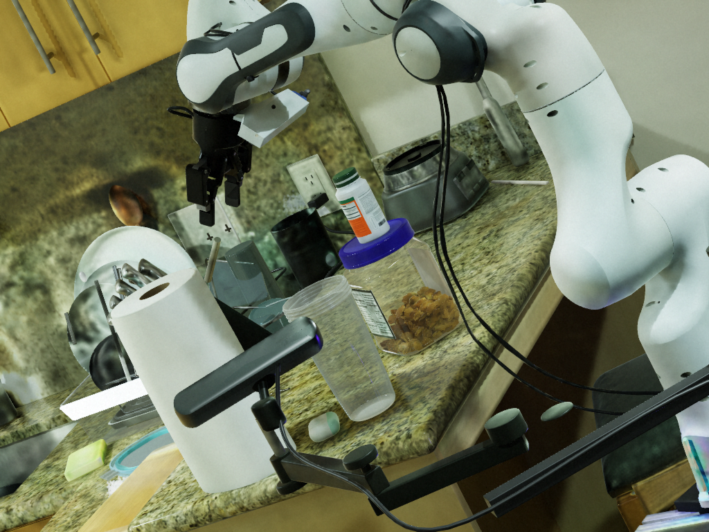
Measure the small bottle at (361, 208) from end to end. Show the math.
Real size ≈ 8.9 cm
Edges: (349, 184), (376, 238)
Size in the image = √((376 − 349)² + (238 − 184)²) = 60 px
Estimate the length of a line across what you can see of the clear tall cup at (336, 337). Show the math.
Real size ≈ 20.6 cm
Edges: (309, 285), (378, 414)
Size in the image = √((378 − 309)² + (414 − 285)²) = 146 px
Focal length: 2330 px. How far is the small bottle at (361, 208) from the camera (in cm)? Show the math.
Distance = focal length × real size / size in the image = 2330 × 8.9 / 60 = 345.6 cm
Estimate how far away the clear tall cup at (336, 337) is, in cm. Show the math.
Distance = focal length × real size / size in the image = 2330 × 20.6 / 146 = 328.8 cm
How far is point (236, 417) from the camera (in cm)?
318.9
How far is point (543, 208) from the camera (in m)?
3.809
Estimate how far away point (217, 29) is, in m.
3.096
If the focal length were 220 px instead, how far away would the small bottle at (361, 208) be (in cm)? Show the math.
Distance = focal length × real size / size in the image = 220 × 8.9 / 60 = 32.6 cm
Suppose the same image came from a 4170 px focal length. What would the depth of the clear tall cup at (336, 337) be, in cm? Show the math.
Distance = focal length × real size / size in the image = 4170 × 20.6 / 146 = 588.4 cm
